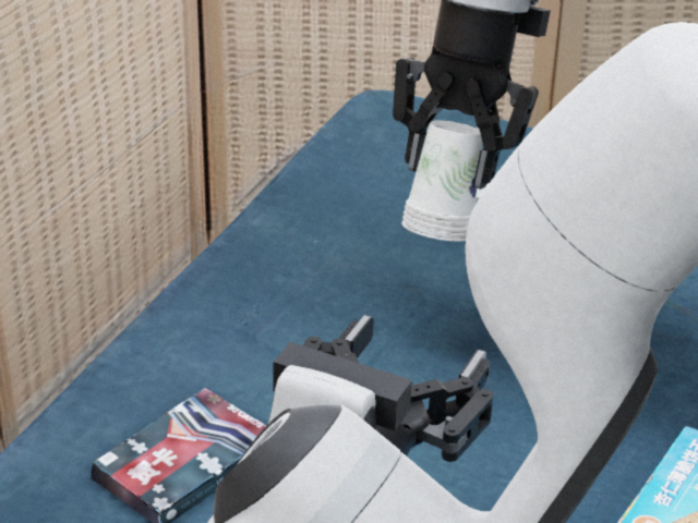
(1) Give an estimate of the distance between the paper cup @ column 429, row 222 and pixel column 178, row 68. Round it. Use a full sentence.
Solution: The distance from the paper cup @ column 429, row 222 to pixel column 178, row 68 is 0.8 m.
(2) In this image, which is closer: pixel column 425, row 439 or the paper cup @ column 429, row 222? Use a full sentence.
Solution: In the comparison between pixel column 425, row 439 and the paper cup @ column 429, row 222, the closer to the camera is pixel column 425, row 439.
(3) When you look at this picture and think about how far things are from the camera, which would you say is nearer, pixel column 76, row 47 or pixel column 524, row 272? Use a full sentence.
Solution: Out of pixel column 76, row 47 and pixel column 524, row 272, closest to the camera is pixel column 524, row 272.
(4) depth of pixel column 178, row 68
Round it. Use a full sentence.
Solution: The distance from the camera to pixel column 178, row 68 is 2.3 m.
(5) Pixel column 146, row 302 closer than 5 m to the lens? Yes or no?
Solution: Yes
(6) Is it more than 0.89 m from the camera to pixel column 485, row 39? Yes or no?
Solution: Yes
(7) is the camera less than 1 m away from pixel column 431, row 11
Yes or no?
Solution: No
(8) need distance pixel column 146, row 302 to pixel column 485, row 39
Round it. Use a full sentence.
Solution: Between pixel column 146, row 302 and pixel column 485, row 39, the distance is 1.0 m.
